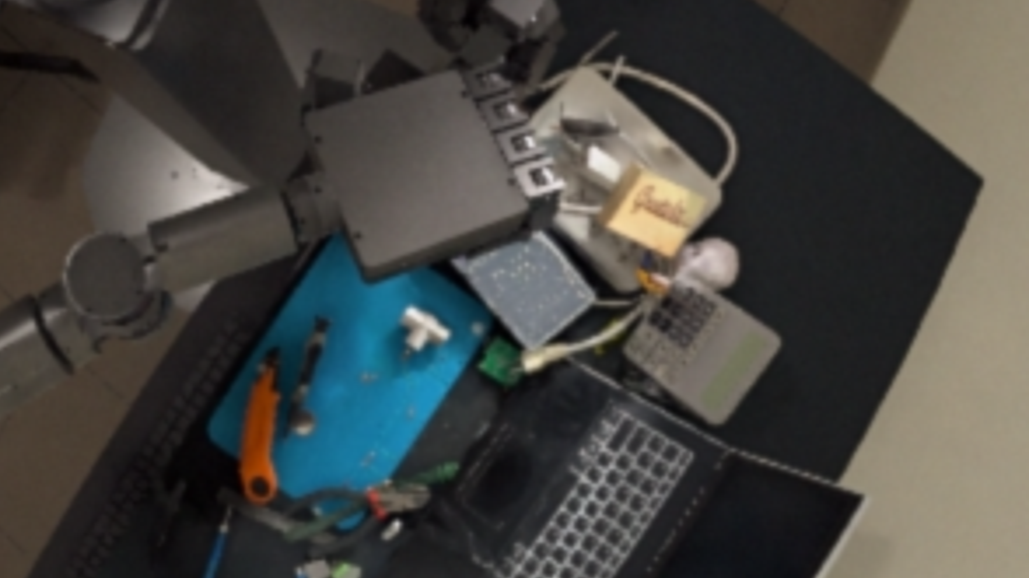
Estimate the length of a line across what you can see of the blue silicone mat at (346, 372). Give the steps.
Actual size ~ 19.5 cm
Edges: (273, 323), (423, 423)
Size in the image = sqrt((423 - 273)**2 + (423 - 323)**2) = 180 px
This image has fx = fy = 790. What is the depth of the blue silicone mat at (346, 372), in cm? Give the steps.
Distance from the camera = focal length * actual size / size in the image = 790 * 19.5 / 180 = 85.6 cm
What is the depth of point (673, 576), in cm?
60.8
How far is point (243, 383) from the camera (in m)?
0.798
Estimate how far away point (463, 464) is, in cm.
80.2
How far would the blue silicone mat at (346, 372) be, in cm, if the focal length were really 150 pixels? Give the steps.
Distance from the camera = focal length * actual size / size in the image = 150 * 19.5 / 180 = 16.2 cm
